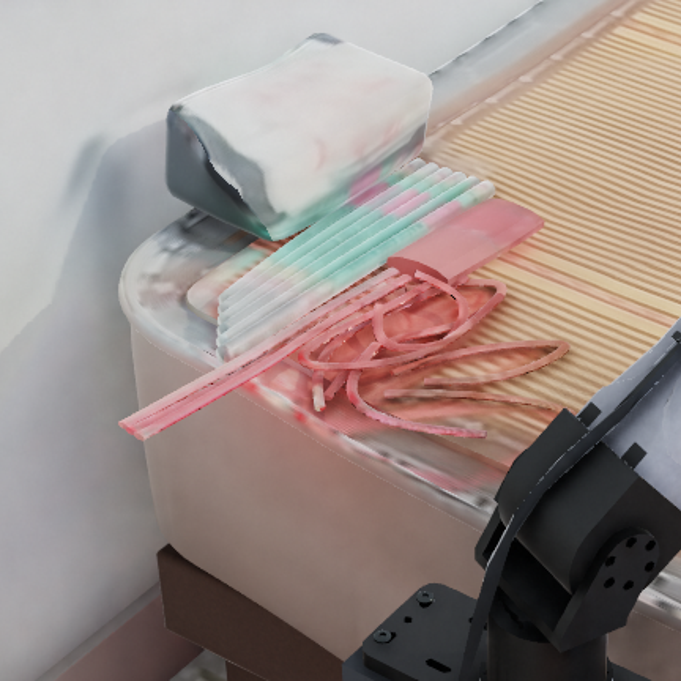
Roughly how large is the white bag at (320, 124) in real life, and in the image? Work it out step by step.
True size ≈ 20.8 cm
Endpoints: (174, 196), (425, 74)
Apparent size = √((425 − 174)² + (196 − 74)²) = 279 px
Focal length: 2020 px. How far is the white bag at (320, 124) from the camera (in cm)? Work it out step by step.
Depth = focal length × true size ÷ apparent size = 2020 × 20.8 ÷ 279 = 150.6 cm
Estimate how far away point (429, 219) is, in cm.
140.7
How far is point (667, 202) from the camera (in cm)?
148.1
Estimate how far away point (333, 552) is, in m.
1.289
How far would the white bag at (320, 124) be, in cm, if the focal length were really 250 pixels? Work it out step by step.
Depth = focal length × true size ÷ apparent size = 250 × 20.8 ÷ 279 = 18.6 cm
